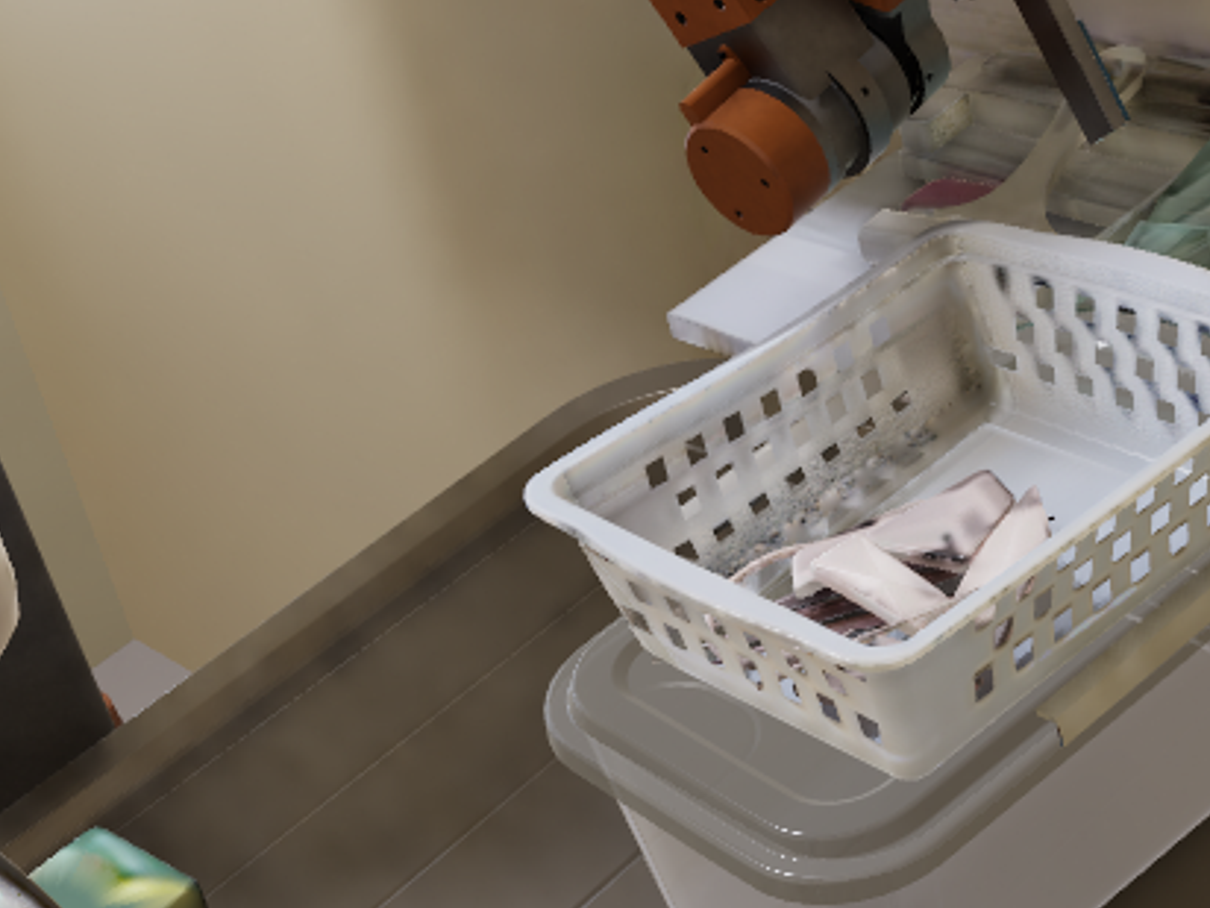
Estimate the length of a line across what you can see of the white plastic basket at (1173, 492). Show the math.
Physical size ≈ 24.9 cm
Edge pixels: (678, 668), (1186, 262)
Apparent size = √((1186 - 678)² + (668 - 262)²) = 650 px
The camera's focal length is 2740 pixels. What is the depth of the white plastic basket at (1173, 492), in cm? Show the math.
Distance = focal length × physical size / apparent size = 2740 × 24.9 / 650 = 105.0 cm
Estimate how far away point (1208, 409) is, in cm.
104.7
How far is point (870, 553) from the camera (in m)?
1.01
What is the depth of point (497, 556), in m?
1.40
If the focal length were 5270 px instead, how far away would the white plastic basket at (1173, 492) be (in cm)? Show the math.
Distance = focal length × physical size / apparent size = 5270 × 24.9 / 650 = 201.9 cm
